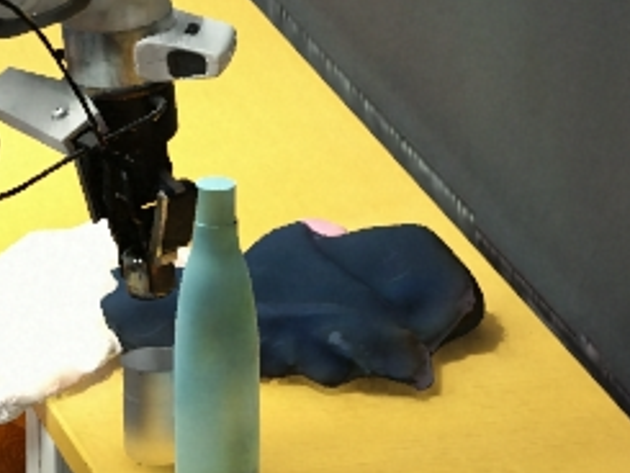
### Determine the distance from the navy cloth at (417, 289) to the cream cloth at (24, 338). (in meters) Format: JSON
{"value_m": 0.34}

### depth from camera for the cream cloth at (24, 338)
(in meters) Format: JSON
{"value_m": 4.85}

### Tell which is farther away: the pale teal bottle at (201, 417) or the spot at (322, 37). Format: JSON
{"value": "spot at (322, 37)"}

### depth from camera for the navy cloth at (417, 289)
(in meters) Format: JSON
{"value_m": 4.85}

